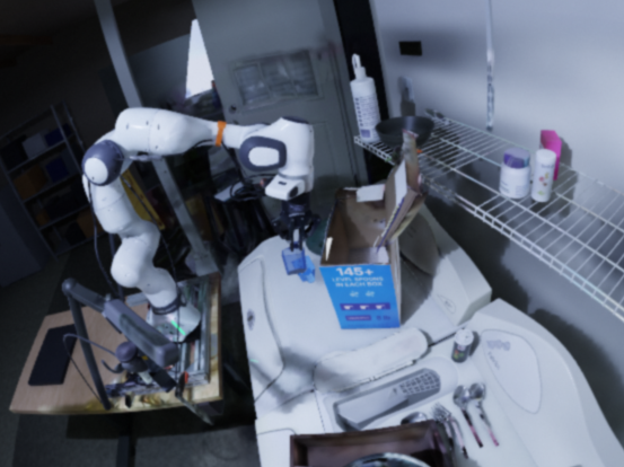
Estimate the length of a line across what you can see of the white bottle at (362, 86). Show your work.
True size ~ 29.4 cm
Edges: (356, 55), (373, 142)
Size in pixels = sqrt((373 - 356)**2 + (142 - 55)**2) = 89 px
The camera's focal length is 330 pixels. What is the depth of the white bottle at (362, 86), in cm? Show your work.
Depth = focal length * true size / size in pixels = 330 * 29.4 / 89 = 109.0 cm
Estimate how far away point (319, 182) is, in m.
2.617
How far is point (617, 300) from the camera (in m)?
0.648
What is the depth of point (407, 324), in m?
0.808
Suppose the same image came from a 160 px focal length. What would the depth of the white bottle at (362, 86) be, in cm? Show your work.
Depth = focal length * true size / size in pixels = 160 * 29.4 / 89 = 52.9 cm
